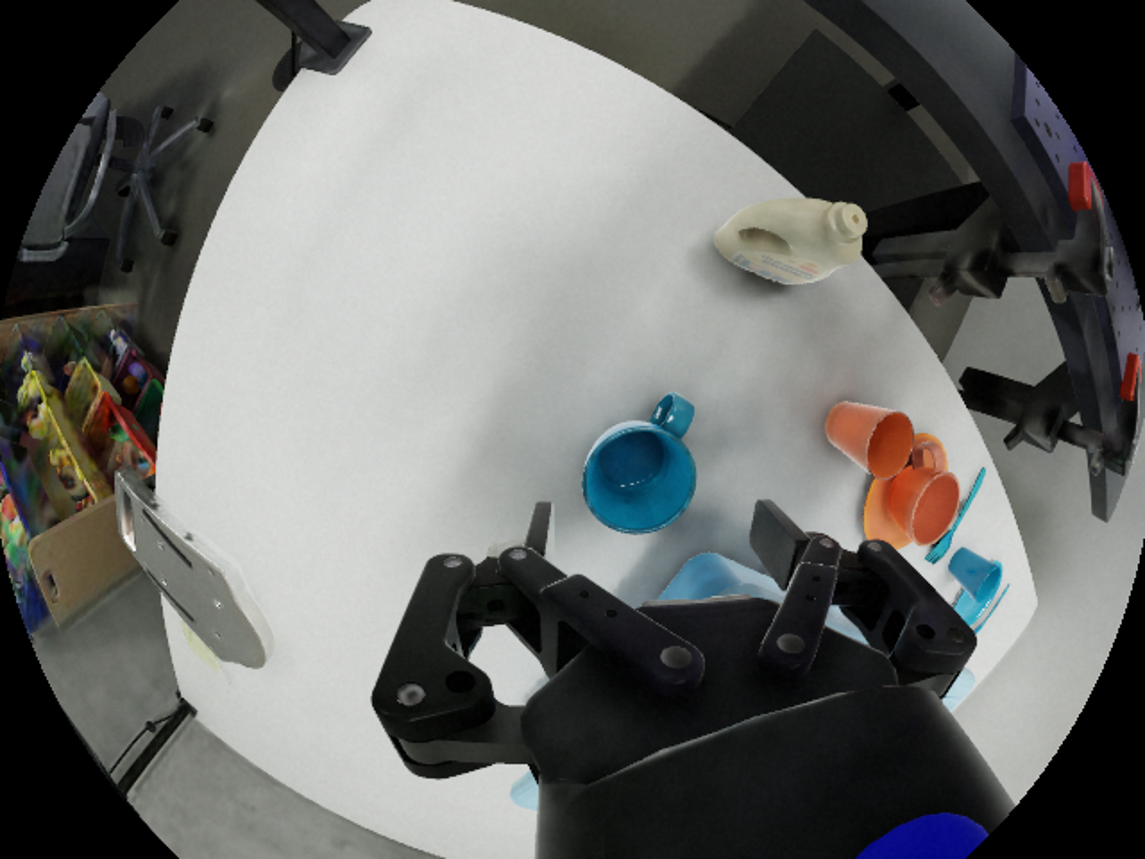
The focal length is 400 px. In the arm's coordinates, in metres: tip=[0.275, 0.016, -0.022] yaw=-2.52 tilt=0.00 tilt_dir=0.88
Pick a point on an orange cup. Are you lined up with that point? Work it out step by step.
Orange cup: pixel (932, 512)
Spot straight below the gripper: (632, 456)
Offset right in the picture ≈ 0.249 m
Offset up in the picture ≈ -0.044 m
Picture right, in the arm's axes = (cos(yaw), sin(yaw)) = (cos(-2.52), sin(-2.52)) = (-0.813, -0.582)
Picture up, in the arm's axes = (-sin(yaw), cos(yaw)) = (0.582, -0.813)
Move = offset right × picture right + offset up × picture up = 0.249 × (-0.813, -0.582) + (-0.044) × (0.582, -0.813) = (-0.228, -0.109) m
Target = tip + move = (0.275, 0.016) + (-0.228, -0.109) = (0.047, -0.093) m
Distance to move = √((-0.228)² + (-0.109)²) = 0.253 m
Lined up (within 0.02 m)? 0.253 ≥ 0.02, so no
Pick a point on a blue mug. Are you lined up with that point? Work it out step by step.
Blue mug: pixel (632, 494)
Spot straight below the gripper: (632, 456)
Offset right in the picture ≈ 0.000 m
Offset up in the picture ≈ -0.022 m
Picture right, in the arm's axes = (cos(yaw), sin(yaw)) = (cos(-2.52), sin(-2.52)) = (-0.813, -0.582)
Picture up, in the arm's axes = (-sin(yaw), cos(yaw)) = (0.582, -0.813)
Move = offset right × picture right + offset up × picture up = 0.000 × (-0.813, -0.582) + (-0.022) × (0.582, -0.813) = (-0.013, 0.018) m
Target = tip + move = (0.275, 0.016) + (-0.013, 0.018) = (0.262, 0.034) m
Distance to move = √((-0.013)² + 0.018²) = 0.022 m
Lined up (within 0.02 m)? 0.022 ≥ 0.02, so no
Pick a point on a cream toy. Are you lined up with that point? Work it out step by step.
Cream toy: pixel (809, 255)
Spot straight below the gripper: (632, 456)
Offset right in the picture ≈ 0.071 m
Offset up in the picture ≈ 0.114 m
Picture right, in the arm's axes = (cos(yaw), sin(yaw)) = (cos(-2.52), sin(-2.52)) = (-0.813, -0.582)
Picture up, in the arm's axes = (-sin(yaw), cos(yaw)) = (0.582, -0.813)
Move = offset right × picture right + offset up × picture up = 0.071 × (-0.813, -0.582) + 0.114 × (0.582, -0.813) = (0.009, -0.134) m
Target = tip + move = (0.275, 0.016) + (0.009, -0.134) = (0.284, -0.118) m
Distance to move = √(0.009² + (-0.134)²) = 0.134 m
Lined up (within 0.02 m)? 0.134 ≥ 0.02, so no
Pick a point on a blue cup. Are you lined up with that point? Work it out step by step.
Blue cup: pixel (972, 571)
Spot straight below the gripper: (632, 456)
Offset right in the picture ≈ 0.343 m
Offset up in the picture ≈ -0.112 m
Picture right, in the arm's axes = (cos(yaw), sin(yaw)) = (cos(-2.52), sin(-2.52)) = (-0.813, -0.582)
Picture up, in the arm's axes = (-sin(yaw), cos(yaw)) = (0.582, -0.813)
Move = offset right × picture right + offset up × picture up = 0.343 × (-0.813, -0.582) + (-0.112) × (0.582, -0.813) = (-0.344, -0.109) m
Target = tip + move = (0.275, 0.016) + (-0.344, -0.109) = (-0.069, -0.093) m
Distance to move = √((-0.344)² + (-0.109)²) = 0.361 m
Lined up (within 0.02 m)? 0.361 ≥ 0.02, so no
